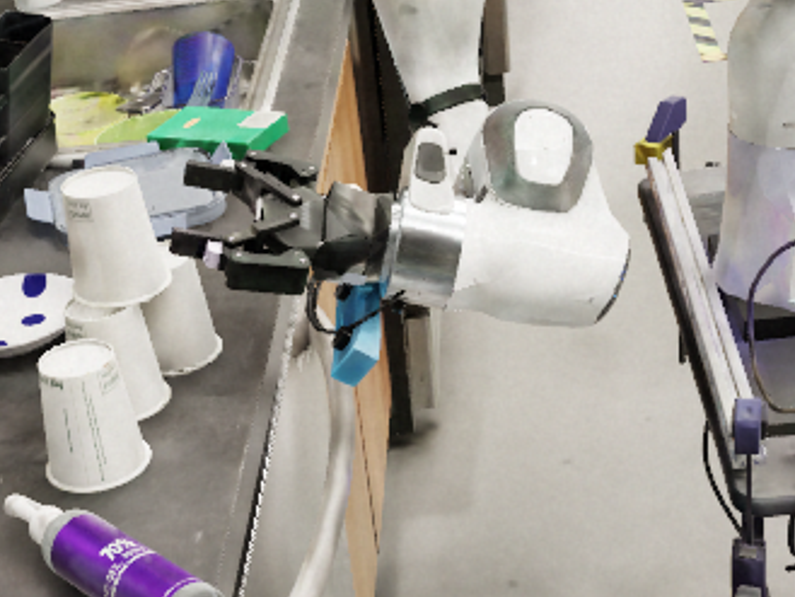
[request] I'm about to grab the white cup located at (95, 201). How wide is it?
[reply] 0.07 meters
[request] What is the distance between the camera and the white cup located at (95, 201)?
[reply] 1.26 meters
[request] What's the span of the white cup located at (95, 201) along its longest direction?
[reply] 0.11 meters
